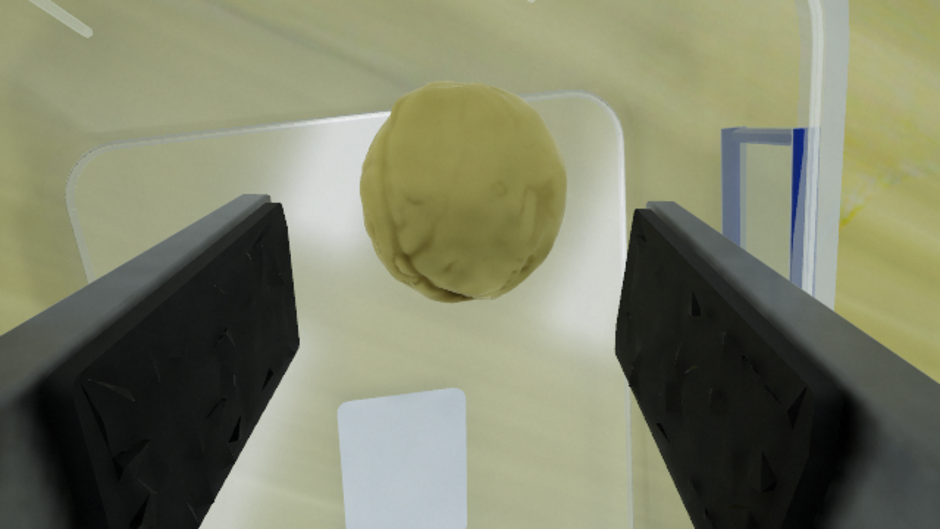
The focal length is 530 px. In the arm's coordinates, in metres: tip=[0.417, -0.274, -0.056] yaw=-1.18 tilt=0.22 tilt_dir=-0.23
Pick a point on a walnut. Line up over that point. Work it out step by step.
Walnut: at (457, 187)
Going straight down, the gripper lands at: (453, 269)
Offset right in the picture ≈ 0.000 m
Offset up in the picture ≈ 0.014 m
Picture right, in the arm's axes = (cos(yaw), sin(yaw)) = (cos(-1.18), sin(-1.18)) = (0.381, -0.925)
Picture up, in the arm's axes = (-sin(yaw), cos(yaw)) = (0.925, 0.381)
Move = offset right × picture right + offset up × picture up = 0.000 × (0.381, -0.925) + 0.014 × (0.925, 0.381) = (0.013, 0.005) m
Goal = tip + move = (0.417, -0.274) + (0.013, 0.005) = (0.430, -0.269) m
Length of the move = √(0.013² + 0.005²) = 0.014 m
Lined up already (within 0.02 m)? 0.014 < 0.02, so yes
